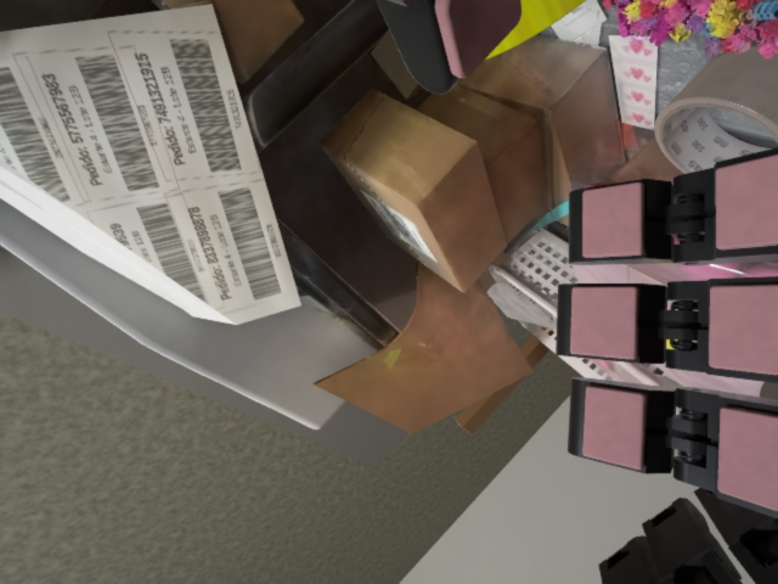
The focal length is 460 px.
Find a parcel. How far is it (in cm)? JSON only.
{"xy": [461, 225], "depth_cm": 38.1}
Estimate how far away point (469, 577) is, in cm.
160.7
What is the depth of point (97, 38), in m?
0.279
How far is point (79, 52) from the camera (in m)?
0.279
